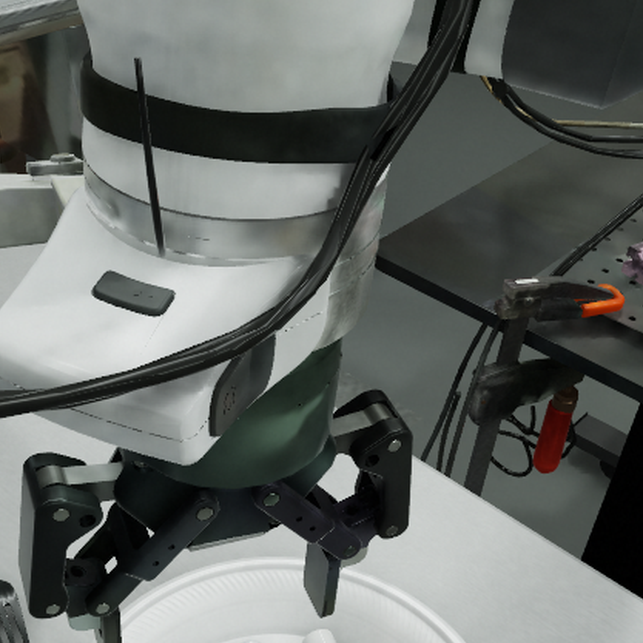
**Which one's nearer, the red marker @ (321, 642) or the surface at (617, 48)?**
the surface at (617, 48)

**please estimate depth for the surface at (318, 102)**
25.3 centimeters

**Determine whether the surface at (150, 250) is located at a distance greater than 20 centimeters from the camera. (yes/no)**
yes

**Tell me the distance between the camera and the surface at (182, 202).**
25.9 centimeters

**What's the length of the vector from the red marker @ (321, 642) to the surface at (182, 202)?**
34.5 centimeters

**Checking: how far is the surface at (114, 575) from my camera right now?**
35.9 centimeters

